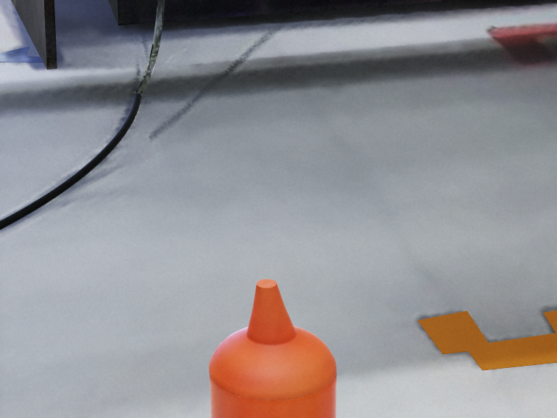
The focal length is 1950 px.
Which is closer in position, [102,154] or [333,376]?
[333,376]

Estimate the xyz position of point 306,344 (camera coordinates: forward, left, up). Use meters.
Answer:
(0.525, -0.008, -0.036)

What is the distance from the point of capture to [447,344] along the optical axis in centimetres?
166.5

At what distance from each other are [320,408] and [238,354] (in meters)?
0.03

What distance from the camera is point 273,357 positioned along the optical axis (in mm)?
519

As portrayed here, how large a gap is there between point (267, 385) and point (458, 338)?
46.10 inches

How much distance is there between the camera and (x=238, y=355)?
522 millimetres

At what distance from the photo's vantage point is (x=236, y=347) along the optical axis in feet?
1.72

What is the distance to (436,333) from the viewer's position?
5.521 ft

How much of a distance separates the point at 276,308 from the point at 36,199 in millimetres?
1433

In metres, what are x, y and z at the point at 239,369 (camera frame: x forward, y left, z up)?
(0.519, 0.010, -0.043)

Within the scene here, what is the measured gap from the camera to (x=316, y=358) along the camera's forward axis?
0.52 m

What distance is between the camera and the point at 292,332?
0.52 metres

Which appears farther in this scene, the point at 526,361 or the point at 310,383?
the point at 526,361

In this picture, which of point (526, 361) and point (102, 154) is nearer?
point (526, 361)

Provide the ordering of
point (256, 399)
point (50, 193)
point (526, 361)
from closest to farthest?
point (256, 399), point (526, 361), point (50, 193)

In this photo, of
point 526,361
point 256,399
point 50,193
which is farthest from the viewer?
point 50,193

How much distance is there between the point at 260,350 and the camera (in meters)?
0.52

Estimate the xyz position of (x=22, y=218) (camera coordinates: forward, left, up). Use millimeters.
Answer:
(1907, 250, -9)

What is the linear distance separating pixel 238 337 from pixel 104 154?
1.52 m

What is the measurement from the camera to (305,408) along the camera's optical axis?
52.0 cm

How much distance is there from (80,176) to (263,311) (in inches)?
58.43
